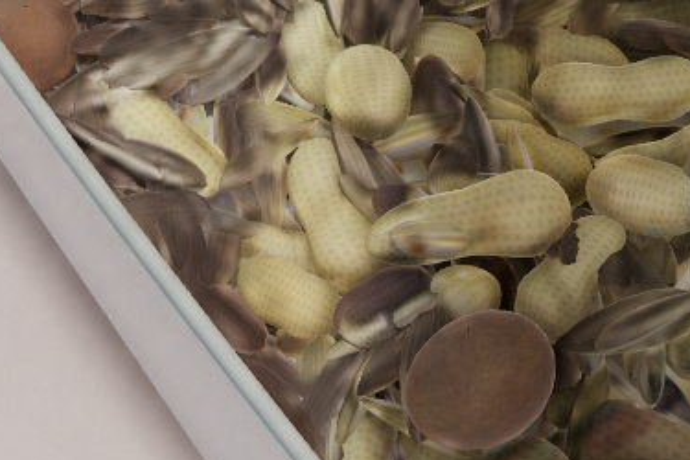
Along the camera's viewing axis, the reddish-brown ball at column 486, row 352 is 10.3 inches out.
The reddish-brown ball at column 486, row 352 is roughly 0.9 inches across.
The segment joining the peanut at column 571, row 287 and the dark purplish-brown peanut at column 365, row 300 has a length of 1.2 inches.
